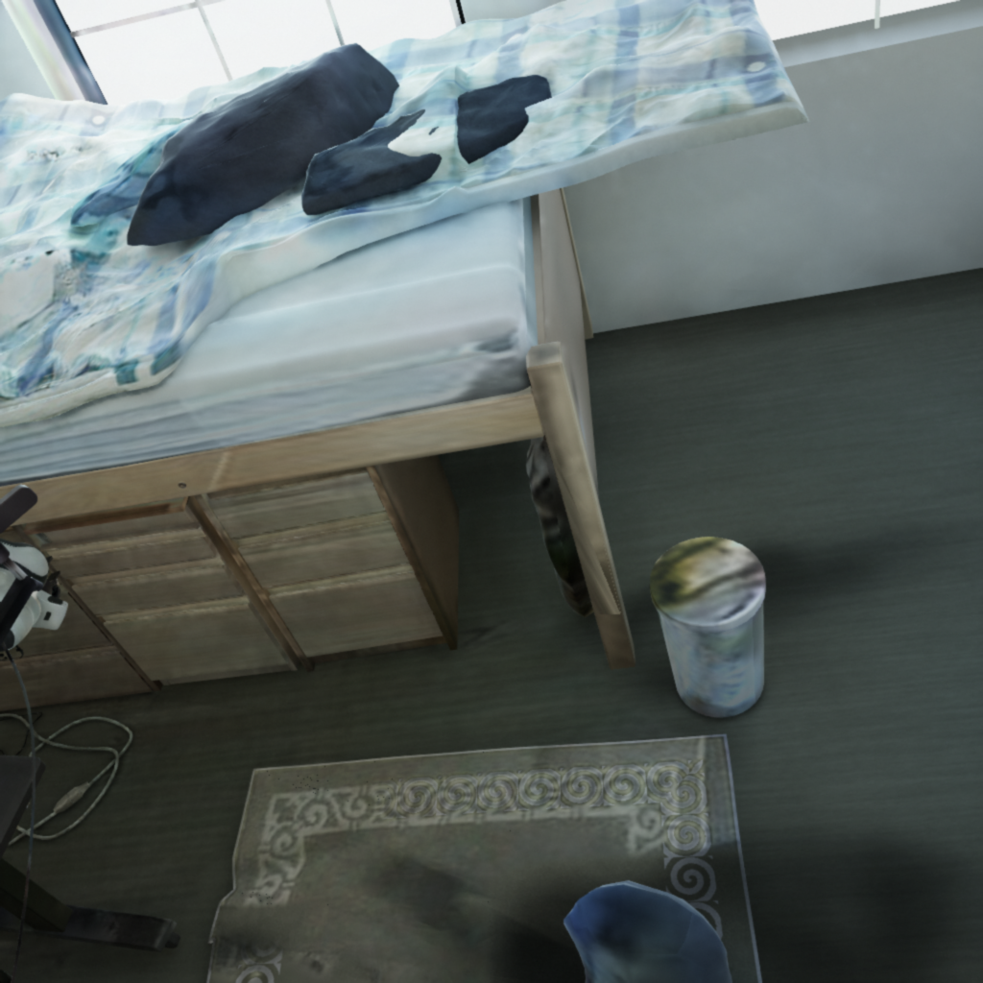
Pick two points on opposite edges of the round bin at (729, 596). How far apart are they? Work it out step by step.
Real size ≈ 21.4 cm
Opposite edges: (661, 626), (763, 626)
Apparent size = 763 - 661 = 102 px
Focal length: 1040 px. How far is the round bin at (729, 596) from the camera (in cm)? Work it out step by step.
Depth = focal length × real size / apparent size = 1040 × 21.4 / 102 = 218.2 cm
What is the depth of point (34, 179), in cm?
261.2
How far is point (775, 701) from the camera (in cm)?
240.7
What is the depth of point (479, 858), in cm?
229.8
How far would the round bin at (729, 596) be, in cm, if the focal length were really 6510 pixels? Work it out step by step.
Depth = focal length × real size / apparent size = 6510 × 21.4 / 102 = 1365.8 cm
